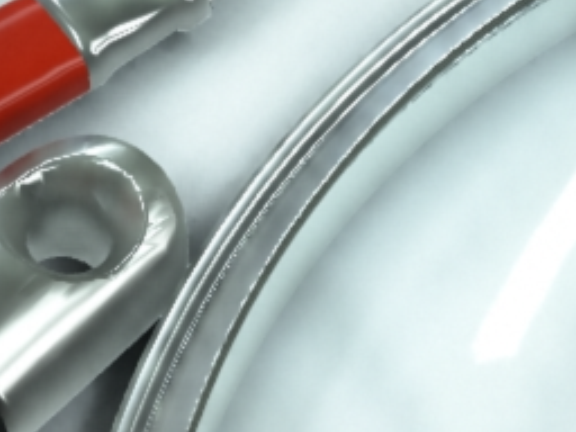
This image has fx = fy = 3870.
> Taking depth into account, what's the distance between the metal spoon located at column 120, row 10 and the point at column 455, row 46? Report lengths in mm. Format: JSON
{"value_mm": 39}
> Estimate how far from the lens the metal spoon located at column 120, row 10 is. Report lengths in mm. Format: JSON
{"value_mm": 440}
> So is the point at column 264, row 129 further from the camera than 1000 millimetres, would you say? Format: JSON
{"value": false}
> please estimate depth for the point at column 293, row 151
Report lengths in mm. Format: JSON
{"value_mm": 429}
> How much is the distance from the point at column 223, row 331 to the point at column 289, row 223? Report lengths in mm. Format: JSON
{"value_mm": 15}
